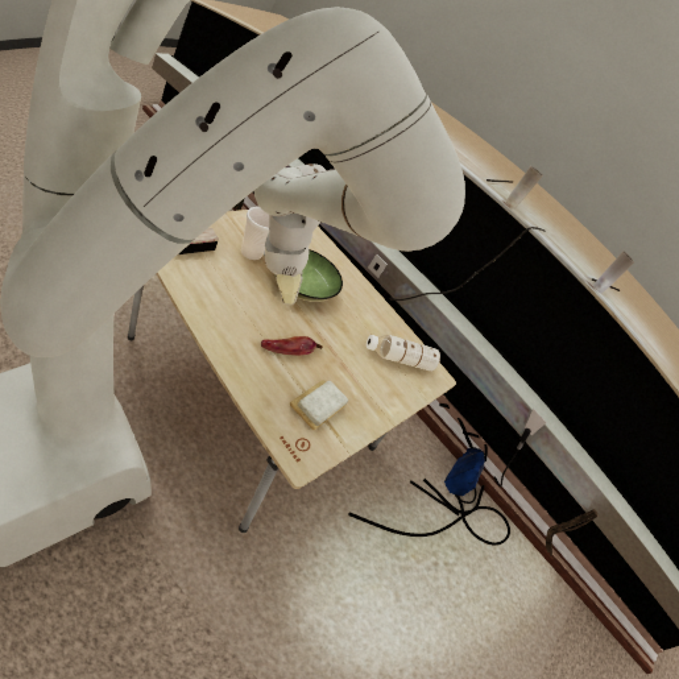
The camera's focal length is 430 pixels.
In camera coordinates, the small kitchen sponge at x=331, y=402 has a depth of 0.906 m.
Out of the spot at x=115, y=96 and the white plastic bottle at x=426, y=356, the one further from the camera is the white plastic bottle at x=426, y=356.
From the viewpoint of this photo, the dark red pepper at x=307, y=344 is 0.983 m away.
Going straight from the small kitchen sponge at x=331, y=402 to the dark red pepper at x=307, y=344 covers 0.156 m.
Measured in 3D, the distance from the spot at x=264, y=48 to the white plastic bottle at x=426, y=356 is 0.935 m.
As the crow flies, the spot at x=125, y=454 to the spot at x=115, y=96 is 0.725 m.
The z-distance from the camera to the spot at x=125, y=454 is 0.830 m.
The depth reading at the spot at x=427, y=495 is 1.436 m.
